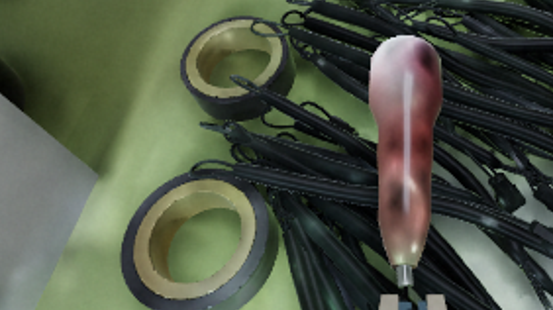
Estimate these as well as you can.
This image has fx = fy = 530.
How far away does the surface at <524, 87> sit from the point where this was shot?
(A) 21 centimeters (B) 10 centimeters (C) 14 centimeters (D) 7 centimeters
(A)
what is distance of the surface at <306, 269> to the camera
(A) 2 centimeters (B) 4 centimeters (C) 9 centimeters (D) 20 centimeters
(D)
Which of the surface at <422, 69> and the tape roll at <242, 269> is at the greater distance from the camera?
(A) the tape roll at <242, 269> (B) the surface at <422, 69>
(A)
Compared with the surface at <383, 97>, is the surface at <81, 216> farther from the camera?
(A) No (B) Yes
(B)
Would the surface at <228, 222> be farther from the viewpoint than the surface at <57, 18>?
(A) Yes (B) No
(B)
Straight-line distance, the surface at <422, 69> to the tape roll at <242, 269>?
(A) 3 centimeters (B) 6 centimeters (C) 10 centimeters (D) 2 centimeters
(C)
Now find how far the surface at <228, 222> is from the surface at <57, 18>.
(A) 24 centimeters (B) 16 centimeters (C) 10 centimeters (D) 38 centimeters
(B)
